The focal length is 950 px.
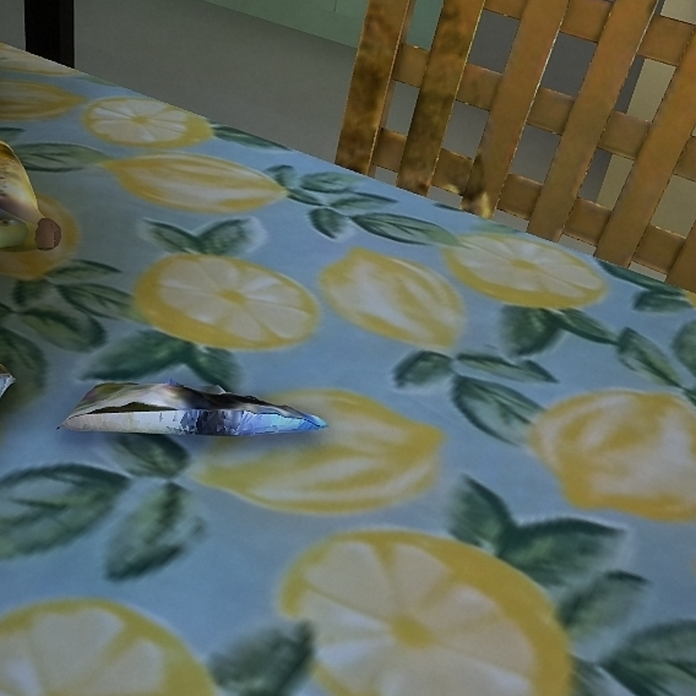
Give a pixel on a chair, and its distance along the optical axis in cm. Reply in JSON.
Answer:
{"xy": [424, 161], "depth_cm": 74.5}

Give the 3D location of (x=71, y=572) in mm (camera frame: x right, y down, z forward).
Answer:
(-76, 62, 256)

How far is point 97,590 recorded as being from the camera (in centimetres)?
25.2

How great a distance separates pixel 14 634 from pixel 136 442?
8.4 cm

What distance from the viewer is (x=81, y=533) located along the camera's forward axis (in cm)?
26.9

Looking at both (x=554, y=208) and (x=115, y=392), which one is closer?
(x=115, y=392)

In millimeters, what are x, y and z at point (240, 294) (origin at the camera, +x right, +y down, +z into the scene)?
(-45, -22, 399)

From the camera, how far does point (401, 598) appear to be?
26.9 cm

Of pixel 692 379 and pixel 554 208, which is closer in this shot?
pixel 692 379

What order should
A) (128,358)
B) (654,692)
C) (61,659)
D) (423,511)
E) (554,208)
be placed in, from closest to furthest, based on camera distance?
(61,659), (654,692), (423,511), (128,358), (554,208)

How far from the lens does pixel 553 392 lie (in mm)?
374

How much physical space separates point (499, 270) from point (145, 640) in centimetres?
27.4

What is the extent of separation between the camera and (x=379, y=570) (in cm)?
27.7

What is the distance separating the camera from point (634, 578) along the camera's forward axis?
0.292 metres

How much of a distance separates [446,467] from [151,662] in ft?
0.417

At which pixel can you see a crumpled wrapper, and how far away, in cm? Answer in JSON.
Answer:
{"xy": [109, 397], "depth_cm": 30.8}

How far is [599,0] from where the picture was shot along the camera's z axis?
0.677 metres

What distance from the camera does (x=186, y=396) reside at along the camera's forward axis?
30.4cm

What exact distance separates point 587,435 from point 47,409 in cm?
19.4
